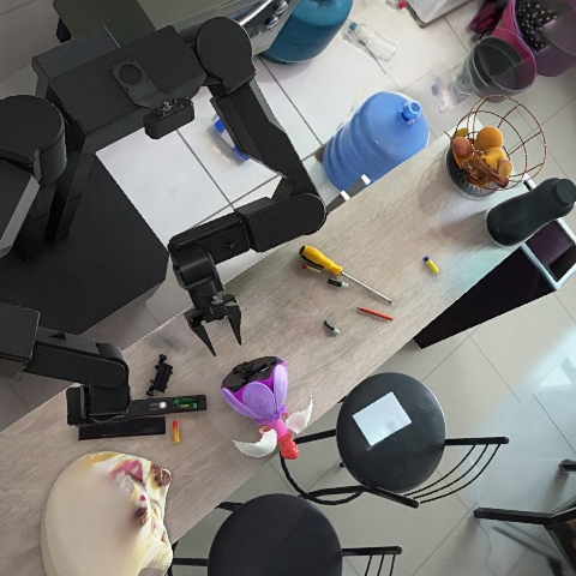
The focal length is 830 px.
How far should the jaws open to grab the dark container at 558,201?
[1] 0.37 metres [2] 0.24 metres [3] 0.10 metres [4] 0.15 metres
[3]
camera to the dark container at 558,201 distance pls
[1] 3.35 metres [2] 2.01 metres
[2]
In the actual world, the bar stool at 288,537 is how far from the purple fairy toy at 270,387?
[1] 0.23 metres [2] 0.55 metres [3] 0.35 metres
[2]
